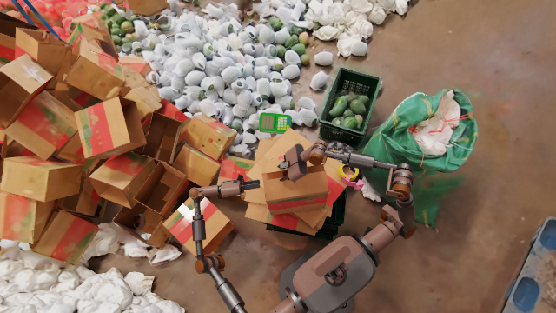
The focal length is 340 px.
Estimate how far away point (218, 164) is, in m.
2.47
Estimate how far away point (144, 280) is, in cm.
241.6
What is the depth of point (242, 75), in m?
2.92
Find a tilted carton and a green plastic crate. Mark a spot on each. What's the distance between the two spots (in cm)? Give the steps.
Tilted carton: pixel (112, 137), depth: about 204.6 cm
Green plastic crate: pixel (373, 80), depth: about 277.0 cm
Gap across the image: about 182.8 cm
Depth gap = 277.0 - 204.6 = 72.4 cm
Straight-line distance = sqrt(gap across the image^2 + depth gap^2) = sqrt(182.8^2 + 72.4^2) = 196.6 cm
